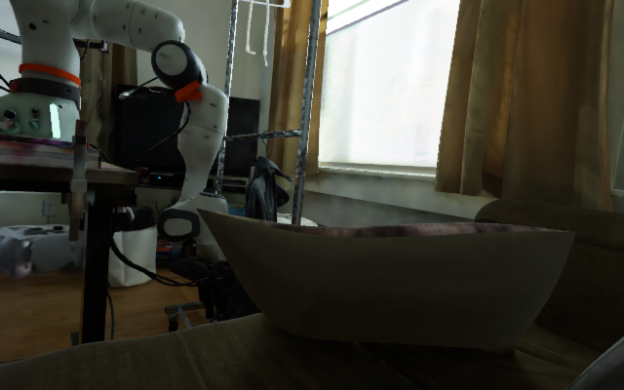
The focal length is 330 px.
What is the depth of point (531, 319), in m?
0.433
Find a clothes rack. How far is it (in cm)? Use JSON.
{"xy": [304, 140], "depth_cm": 86.5}
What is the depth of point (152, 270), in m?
2.080
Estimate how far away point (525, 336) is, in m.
0.717
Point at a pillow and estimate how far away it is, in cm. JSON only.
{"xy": [297, 281], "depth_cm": 33.2}
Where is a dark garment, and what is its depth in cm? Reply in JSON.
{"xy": [261, 186], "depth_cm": 92.8}
